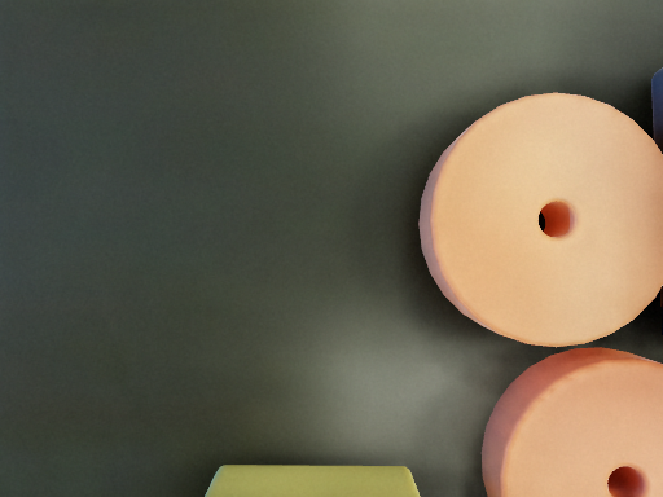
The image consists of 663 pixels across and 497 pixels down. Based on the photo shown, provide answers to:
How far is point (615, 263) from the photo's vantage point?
0.080m

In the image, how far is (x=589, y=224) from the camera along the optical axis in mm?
80

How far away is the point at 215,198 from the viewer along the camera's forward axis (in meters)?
0.091

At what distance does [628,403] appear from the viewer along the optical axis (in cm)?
8.0

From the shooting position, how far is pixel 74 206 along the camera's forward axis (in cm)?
9.1

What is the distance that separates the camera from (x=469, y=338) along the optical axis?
0.091 meters

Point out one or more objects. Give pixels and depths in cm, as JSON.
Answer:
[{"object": "orange disc", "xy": [622, 250], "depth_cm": 8.0}]

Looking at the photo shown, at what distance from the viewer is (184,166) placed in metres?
0.091

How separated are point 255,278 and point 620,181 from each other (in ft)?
0.184

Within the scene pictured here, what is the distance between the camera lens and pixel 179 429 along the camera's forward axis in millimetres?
91

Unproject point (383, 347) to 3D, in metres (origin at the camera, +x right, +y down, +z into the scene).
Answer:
(0.008, 0.016, 0.091)

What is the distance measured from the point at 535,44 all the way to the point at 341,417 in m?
0.068

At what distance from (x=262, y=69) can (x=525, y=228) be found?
48 millimetres

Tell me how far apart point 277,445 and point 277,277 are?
0.027 metres

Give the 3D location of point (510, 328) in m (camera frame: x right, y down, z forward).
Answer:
(0.025, 0.011, 0.080)
